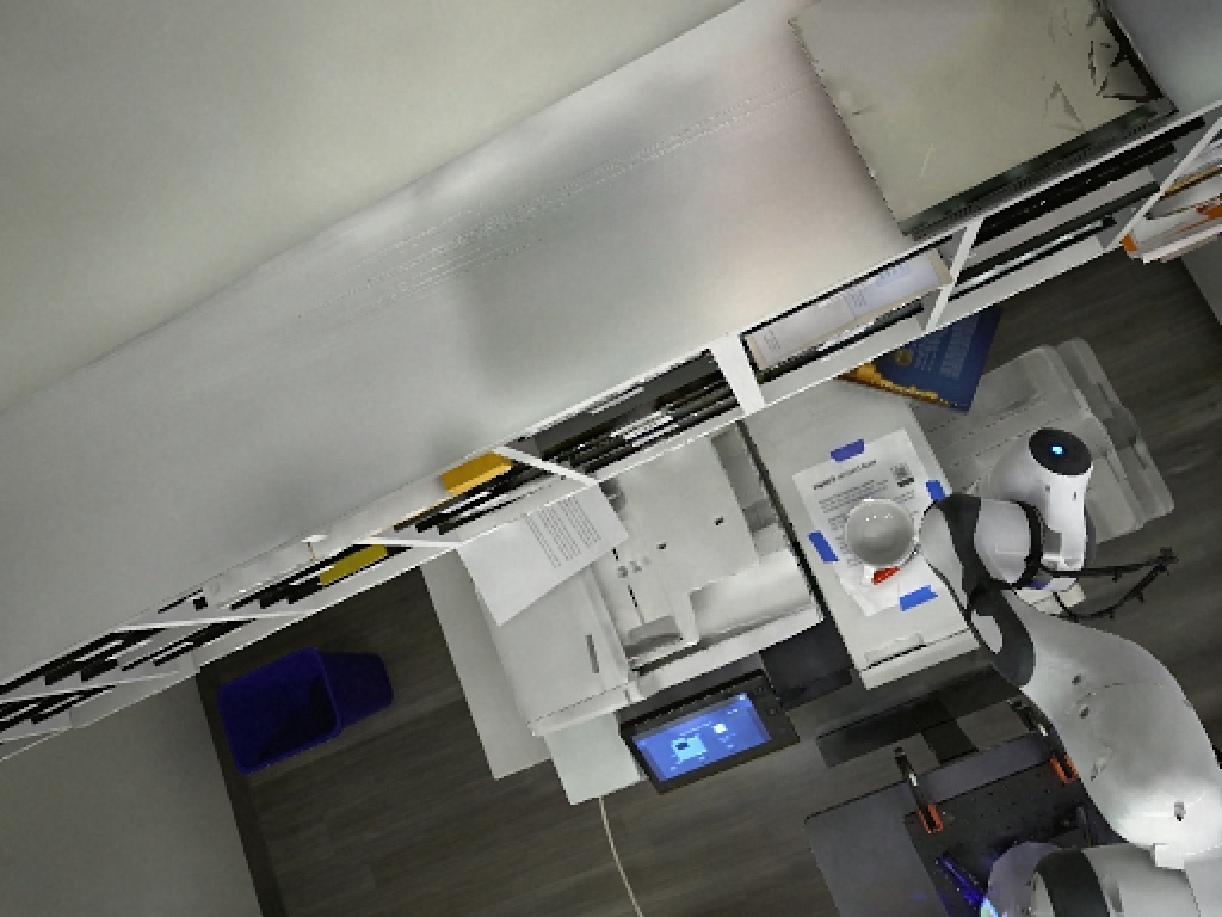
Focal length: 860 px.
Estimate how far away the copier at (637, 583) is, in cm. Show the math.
True size ≈ 54.1 cm
Edge pixels: (496, 646), (777, 522)
Size in the image = √((777 - 496)² + (646 - 522)²) = 307 px
Distance = focal length · true size / size in the image = 860 · 54.1 / 307 = 151.6 cm
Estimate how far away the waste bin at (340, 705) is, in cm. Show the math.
True size ≈ 27.4 cm
Edge pixels: (284, 657), (321, 742)
Size in the image = √((321 - 284)² + (742 - 657)²) = 93 px
Distance = focal length · true size / size in the image = 860 · 27.4 / 93 = 253.4 cm
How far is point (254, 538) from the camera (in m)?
0.927
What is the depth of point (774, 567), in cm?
152.8
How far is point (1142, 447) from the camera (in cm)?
151.2
